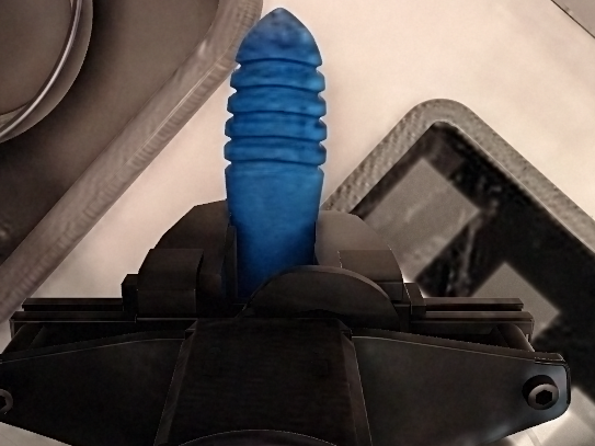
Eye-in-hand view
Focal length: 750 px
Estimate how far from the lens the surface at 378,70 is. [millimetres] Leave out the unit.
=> 232
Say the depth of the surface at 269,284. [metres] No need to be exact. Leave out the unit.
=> 0.13
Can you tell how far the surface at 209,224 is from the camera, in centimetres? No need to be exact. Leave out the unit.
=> 16
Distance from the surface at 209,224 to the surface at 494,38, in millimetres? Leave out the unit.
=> 117
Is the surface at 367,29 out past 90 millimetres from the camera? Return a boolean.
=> true
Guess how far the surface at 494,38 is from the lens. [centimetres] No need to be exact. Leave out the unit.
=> 23
